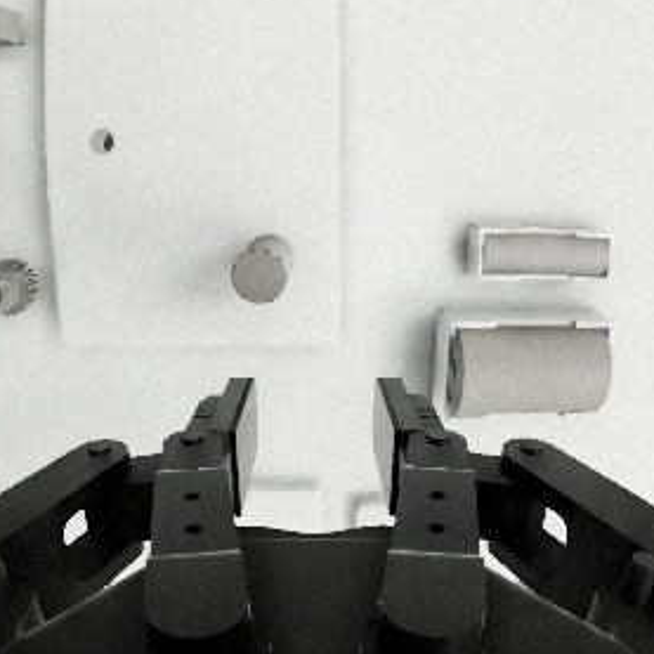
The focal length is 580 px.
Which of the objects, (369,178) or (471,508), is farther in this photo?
(369,178)

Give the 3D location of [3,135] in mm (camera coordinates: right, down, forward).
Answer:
(-127, -76, 197)

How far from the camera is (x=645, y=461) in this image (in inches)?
9.45

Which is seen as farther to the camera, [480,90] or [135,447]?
[135,447]

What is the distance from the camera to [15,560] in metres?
0.079

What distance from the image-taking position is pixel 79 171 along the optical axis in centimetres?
18.9

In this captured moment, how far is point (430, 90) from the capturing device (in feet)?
0.647

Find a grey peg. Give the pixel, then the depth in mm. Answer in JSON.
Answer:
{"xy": [258, 275], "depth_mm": 164}

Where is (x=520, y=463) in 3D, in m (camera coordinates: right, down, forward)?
(0.037, 0.026, 0.104)

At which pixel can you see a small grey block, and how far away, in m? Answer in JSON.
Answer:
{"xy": [1, 31], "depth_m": 0.164}

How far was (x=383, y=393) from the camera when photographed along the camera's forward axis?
143 millimetres

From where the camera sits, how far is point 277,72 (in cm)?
18.2

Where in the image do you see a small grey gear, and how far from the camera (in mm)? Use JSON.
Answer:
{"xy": [5, 286], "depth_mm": 193}

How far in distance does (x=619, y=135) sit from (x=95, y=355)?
0.744 feet

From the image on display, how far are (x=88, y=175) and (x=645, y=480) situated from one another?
0.897 feet

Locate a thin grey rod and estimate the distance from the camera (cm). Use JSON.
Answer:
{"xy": [508, 249], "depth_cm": 19.8}

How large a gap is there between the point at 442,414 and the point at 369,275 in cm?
5.8

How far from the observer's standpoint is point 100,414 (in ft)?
0.749

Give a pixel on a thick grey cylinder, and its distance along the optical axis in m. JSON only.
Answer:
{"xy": [530, 357], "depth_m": 0.193}

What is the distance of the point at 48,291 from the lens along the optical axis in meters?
0.214

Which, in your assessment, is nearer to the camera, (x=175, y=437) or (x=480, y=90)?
(x=175, y=437)

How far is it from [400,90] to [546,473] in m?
0.149
